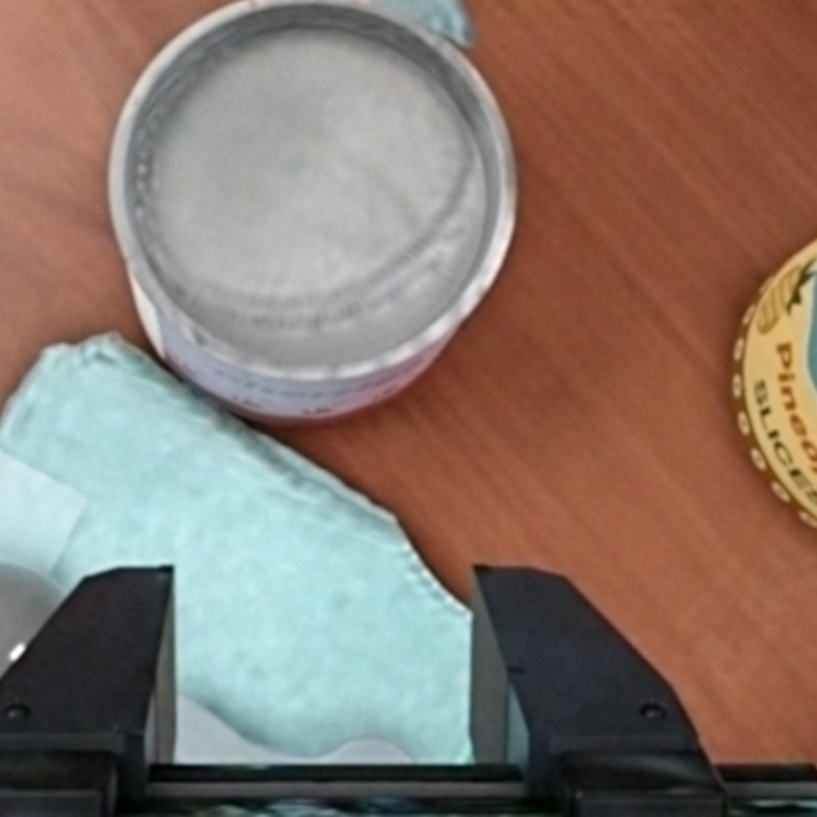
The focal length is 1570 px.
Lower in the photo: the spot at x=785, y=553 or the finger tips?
The finger tips

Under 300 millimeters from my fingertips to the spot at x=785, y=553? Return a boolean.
True

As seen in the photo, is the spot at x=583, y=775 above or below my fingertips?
Below

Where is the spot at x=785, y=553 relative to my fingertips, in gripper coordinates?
Right 90 millimeters, then down 23 millimeters, then forward 90 millimeters

